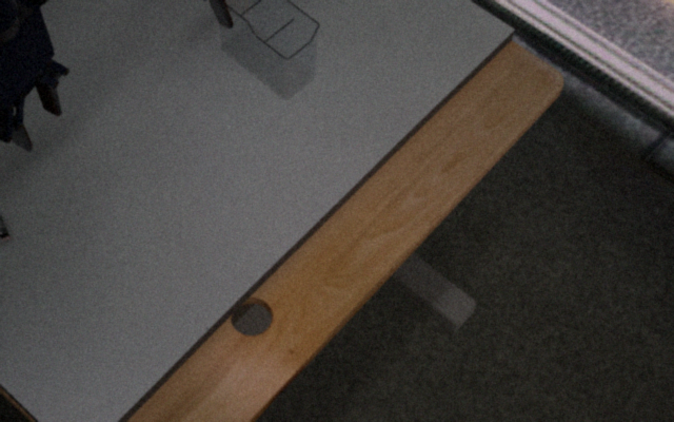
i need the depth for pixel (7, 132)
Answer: Roughly 44.1 inches.
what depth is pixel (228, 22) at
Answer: The camera is 52.0 inches from pixel (228, 22).
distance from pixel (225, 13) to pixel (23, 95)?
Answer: Close to 12.0 inches.
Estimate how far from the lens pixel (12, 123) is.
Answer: Roughly 44.2 inches from the viewpoint.
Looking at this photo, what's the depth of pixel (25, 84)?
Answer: About 43.2 inches from the camera.
